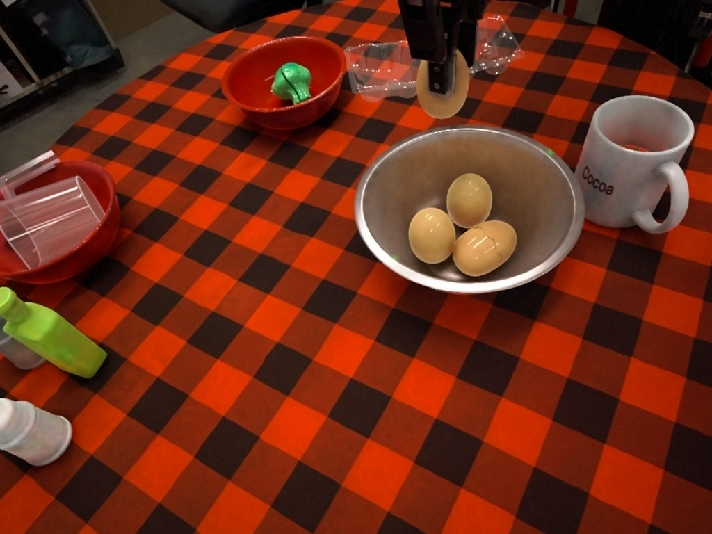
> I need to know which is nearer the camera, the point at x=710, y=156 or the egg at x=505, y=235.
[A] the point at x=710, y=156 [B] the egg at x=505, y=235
B
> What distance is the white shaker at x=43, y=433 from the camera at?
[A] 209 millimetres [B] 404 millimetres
B
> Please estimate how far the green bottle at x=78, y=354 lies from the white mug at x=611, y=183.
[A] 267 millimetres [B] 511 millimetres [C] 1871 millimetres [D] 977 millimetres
B
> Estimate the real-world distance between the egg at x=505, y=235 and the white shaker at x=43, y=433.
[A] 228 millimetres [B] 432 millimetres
B
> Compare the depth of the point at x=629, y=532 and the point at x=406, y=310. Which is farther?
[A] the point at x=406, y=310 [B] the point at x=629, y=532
A
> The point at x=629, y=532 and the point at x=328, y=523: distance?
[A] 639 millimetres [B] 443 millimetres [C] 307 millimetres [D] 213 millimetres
D
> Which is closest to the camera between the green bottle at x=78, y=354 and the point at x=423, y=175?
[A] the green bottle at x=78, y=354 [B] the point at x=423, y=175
A
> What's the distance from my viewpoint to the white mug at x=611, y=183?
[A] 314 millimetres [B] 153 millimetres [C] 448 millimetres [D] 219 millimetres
C
